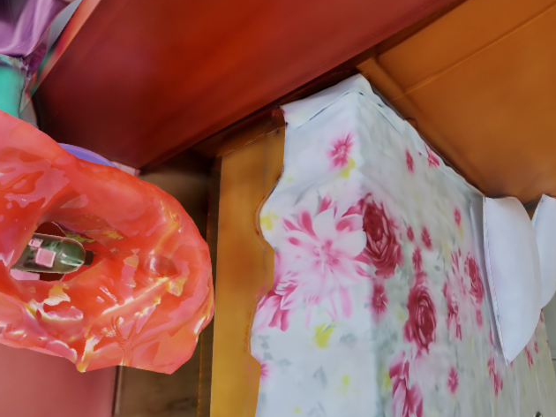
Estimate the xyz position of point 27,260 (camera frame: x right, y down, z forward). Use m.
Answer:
(-0.407, 0.087, 0.536)

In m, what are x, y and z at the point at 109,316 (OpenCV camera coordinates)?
(-0.241, 0.155, 0.473)

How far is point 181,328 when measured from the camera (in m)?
0.49

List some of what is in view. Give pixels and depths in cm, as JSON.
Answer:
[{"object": "orange red plastic bag", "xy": [102, 207], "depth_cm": 50.4}, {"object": "white pillow", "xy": [501, 242], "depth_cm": 104.9}]

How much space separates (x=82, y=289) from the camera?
19.03 inches

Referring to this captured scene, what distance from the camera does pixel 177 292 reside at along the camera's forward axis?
51.2 cm

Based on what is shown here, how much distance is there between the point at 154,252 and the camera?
1.825 ft

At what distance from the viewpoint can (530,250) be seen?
45.64 inches

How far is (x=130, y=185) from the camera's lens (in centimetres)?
49.1

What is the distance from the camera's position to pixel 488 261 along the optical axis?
1.05 metres

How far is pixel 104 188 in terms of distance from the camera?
1.568 ft
